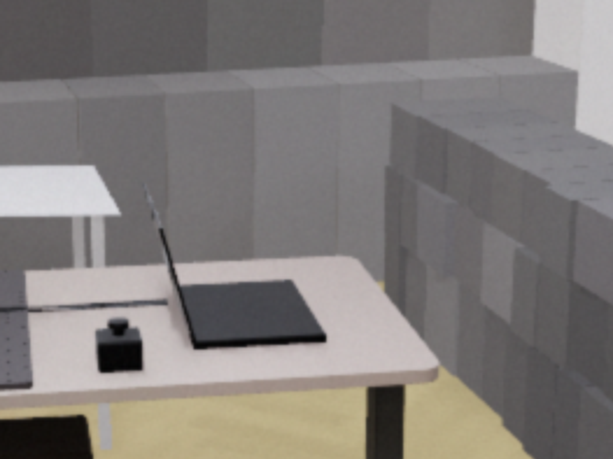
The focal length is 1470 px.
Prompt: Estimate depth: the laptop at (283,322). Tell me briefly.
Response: Close to 2.78 m.

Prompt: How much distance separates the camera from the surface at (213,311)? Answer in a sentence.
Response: It's roughly 2.84 m from the lens.

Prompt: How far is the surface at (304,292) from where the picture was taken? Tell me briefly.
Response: Roughly 3.02 m.

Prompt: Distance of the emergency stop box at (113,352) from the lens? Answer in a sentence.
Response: I'd estimate 2.56 m.

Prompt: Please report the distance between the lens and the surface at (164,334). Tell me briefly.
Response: Close to 2.76 m.

